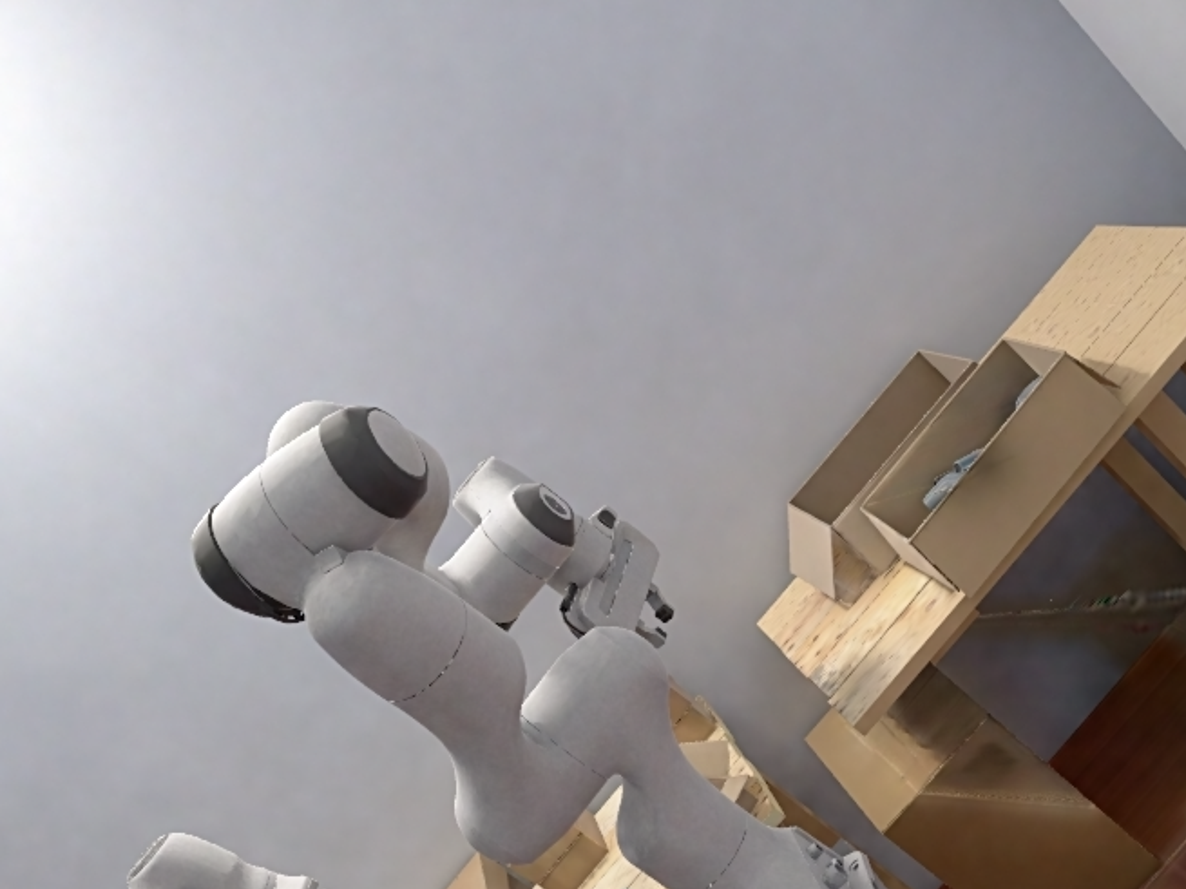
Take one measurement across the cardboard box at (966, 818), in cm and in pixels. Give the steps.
Real size ≈ 21.5 cm
Edge pixels: (925, 867), (1029, 747)
Size in pixels = √((1029 − 925)² + (867 − 747)²) = 159 px
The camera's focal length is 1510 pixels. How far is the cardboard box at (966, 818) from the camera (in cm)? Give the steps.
Distance = focal length × real size / size in pixels = 1510 × 21.5 / 159 = 204.2 cm
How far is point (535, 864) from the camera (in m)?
2.14
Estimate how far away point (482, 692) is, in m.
1.32
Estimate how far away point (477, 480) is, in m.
1.69
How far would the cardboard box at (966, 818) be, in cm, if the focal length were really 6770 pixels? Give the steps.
Distance = focal length × real size / size in pixels = 6770 × 21.5 / 159 = 915.4 cm
